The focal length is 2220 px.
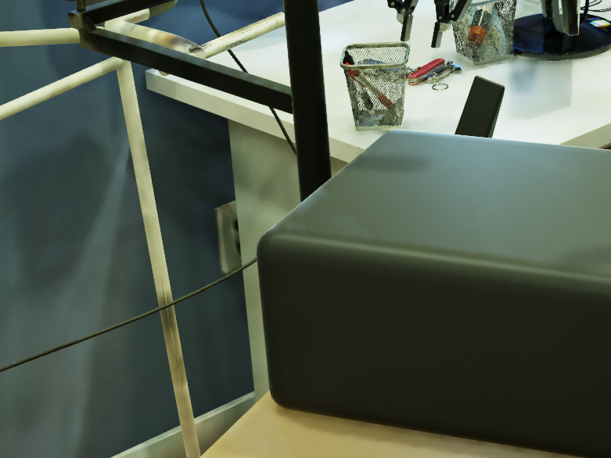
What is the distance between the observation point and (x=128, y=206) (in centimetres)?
365.5

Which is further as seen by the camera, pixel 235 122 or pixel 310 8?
pixel 235 122

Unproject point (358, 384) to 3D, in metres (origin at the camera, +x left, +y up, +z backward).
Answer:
(-0.055, -0.163, -2.316)

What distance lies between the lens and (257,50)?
11.957 feet

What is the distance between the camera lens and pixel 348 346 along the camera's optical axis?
2.30 m

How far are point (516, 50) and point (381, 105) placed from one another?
36.2 cm

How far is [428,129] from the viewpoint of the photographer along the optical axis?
10.686 ft

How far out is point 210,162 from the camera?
147.53 inches

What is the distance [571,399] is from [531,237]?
171mm

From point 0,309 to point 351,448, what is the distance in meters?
1.35

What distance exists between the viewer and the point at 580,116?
10.690 ft

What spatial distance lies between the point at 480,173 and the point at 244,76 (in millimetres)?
312

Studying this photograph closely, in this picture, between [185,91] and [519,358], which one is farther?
[185,91]

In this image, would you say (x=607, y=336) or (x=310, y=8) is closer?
(x=607, y=336)

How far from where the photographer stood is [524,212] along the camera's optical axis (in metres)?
2.31

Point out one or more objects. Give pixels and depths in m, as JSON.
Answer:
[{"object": "mesh container", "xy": [368, 125], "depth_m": 3.283}, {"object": "monitor", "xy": [548, 30], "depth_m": 3.544}, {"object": "black cables", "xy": [586, 7], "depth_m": 3.528}]

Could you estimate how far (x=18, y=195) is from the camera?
3502mm

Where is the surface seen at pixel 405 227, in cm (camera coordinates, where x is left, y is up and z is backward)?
(-10.4, 0.2, -229.7)
